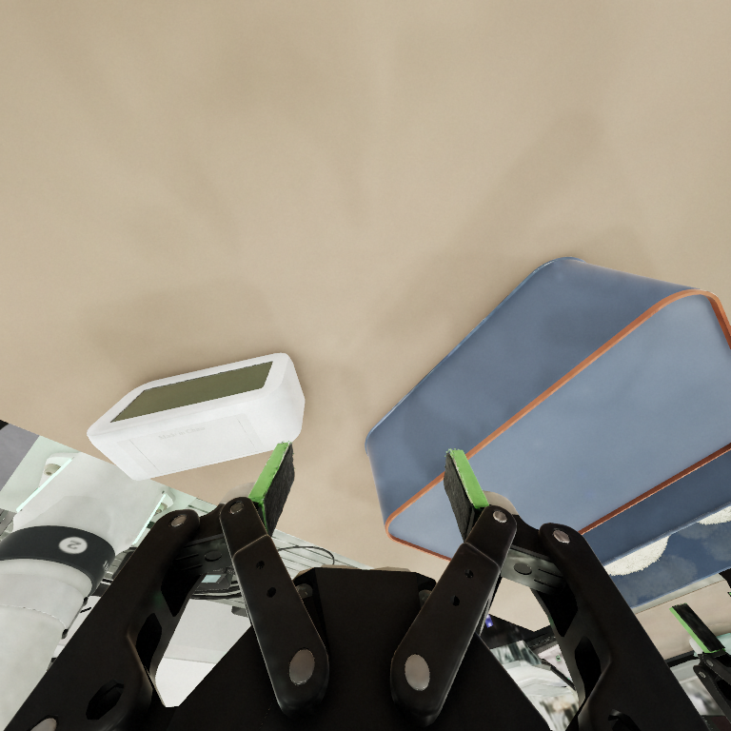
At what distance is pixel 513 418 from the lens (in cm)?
16.7

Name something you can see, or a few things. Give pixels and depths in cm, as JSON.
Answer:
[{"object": "white box", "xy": [229, 408], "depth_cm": 16.9}]

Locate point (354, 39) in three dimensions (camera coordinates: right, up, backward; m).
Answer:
(-0.006, 0.180, -0.144)

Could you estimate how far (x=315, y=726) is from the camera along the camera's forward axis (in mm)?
54

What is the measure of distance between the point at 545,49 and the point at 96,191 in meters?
0.286

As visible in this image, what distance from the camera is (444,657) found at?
0.060 metres

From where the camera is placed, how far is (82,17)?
13.0 cm

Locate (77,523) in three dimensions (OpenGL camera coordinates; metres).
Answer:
(-0.365, -0.201, -0.329)

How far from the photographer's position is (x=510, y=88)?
0.161 meters

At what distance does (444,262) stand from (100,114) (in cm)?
22.8

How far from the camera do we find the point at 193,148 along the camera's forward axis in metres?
0.158

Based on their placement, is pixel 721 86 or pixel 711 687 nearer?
pixel 721 86

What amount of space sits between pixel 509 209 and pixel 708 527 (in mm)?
548

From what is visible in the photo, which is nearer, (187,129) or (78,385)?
(187,129)

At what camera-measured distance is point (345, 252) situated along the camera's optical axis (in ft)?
0.639

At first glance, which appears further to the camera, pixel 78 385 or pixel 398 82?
pixel 78 385

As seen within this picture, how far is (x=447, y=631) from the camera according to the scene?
0.064 meters

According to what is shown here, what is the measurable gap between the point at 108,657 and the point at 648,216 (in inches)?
14.67
